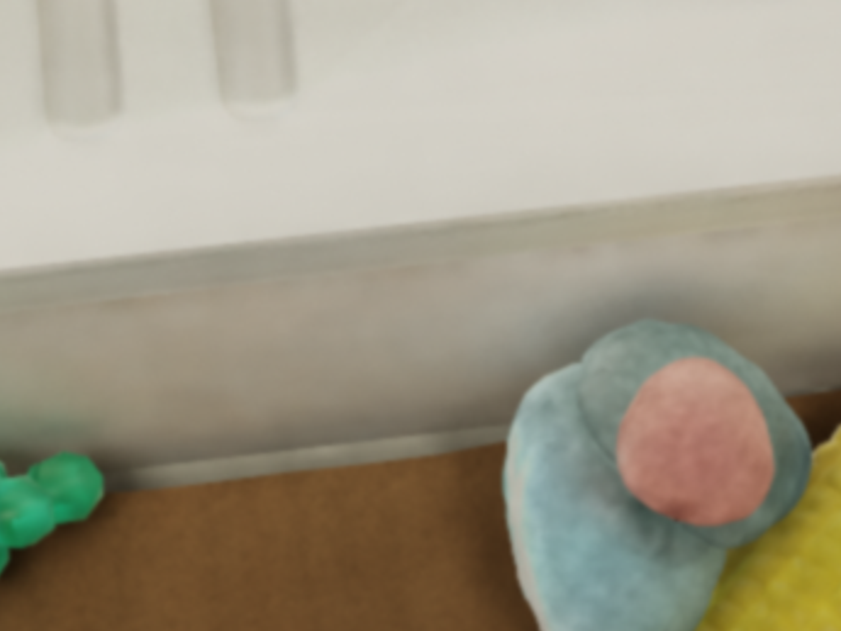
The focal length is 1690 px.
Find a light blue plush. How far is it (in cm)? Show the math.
Position in the image: (608, 549)
Edges: (533, 608), (738, 353)
Span in the image = √((738 − 533)² + (608 − 353)²) = 327 px
True span ≈ 4.5 cm
Depth = focal length × true span / span in the image = 1690 × 4.5 / 327 = 23.3 cm
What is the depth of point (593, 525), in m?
0.220
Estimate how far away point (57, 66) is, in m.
0.178
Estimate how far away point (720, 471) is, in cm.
21.0
